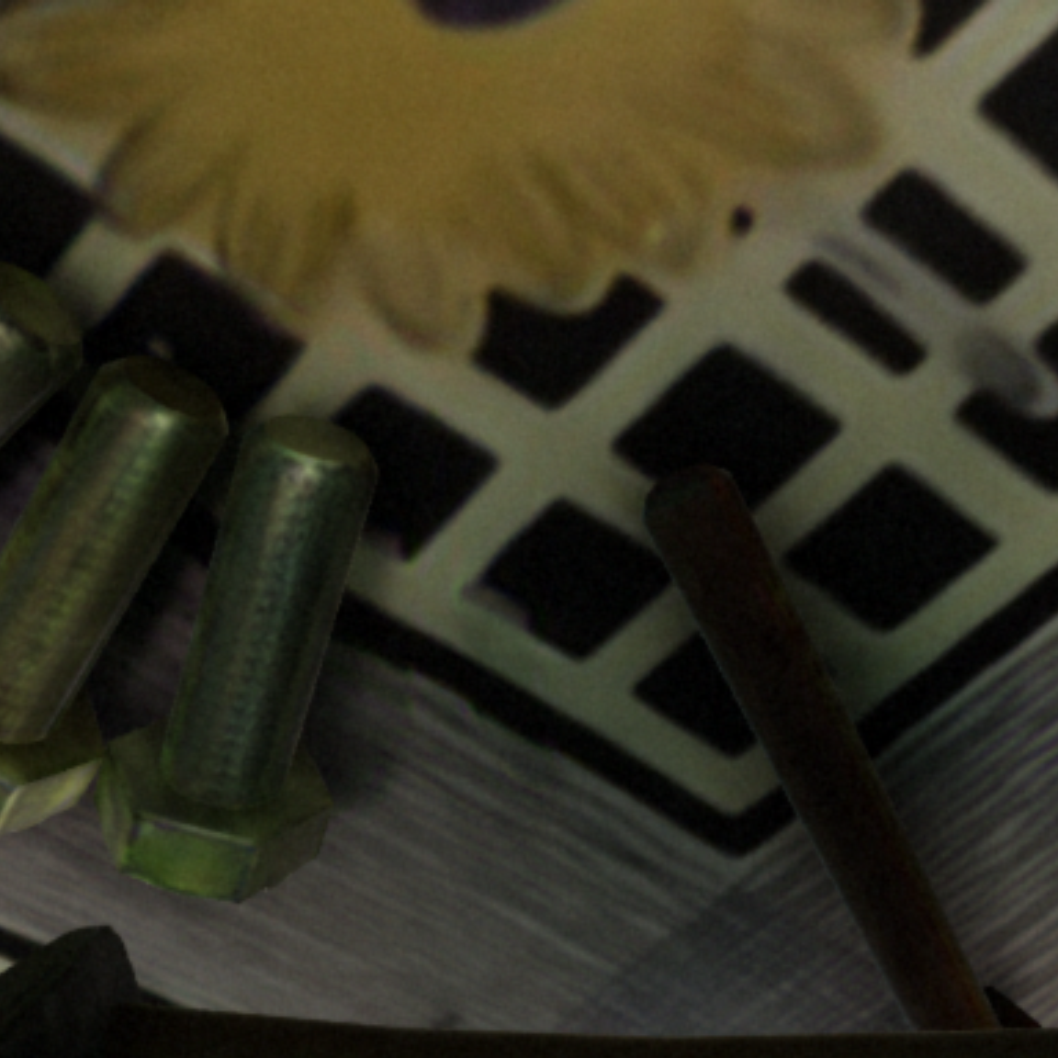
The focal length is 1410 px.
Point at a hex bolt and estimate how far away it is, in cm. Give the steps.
Pixel: (238, 720)
Opposite edges: (190, 897), (303, 416)
Size in pixels = sqrt((303 - 190)**2 + (897 - 416)**2) = 494 px
Actual size ~ 4.6 cm
Distance = focal length * actual size / size in pixels = 1410 * 4.6 / 494 = 13.1 cm
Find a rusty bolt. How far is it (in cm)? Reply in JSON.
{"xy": [783, 651], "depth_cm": 13.1}
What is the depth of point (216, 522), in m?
0.133
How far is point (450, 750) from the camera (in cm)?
14.8
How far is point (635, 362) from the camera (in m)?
0.126
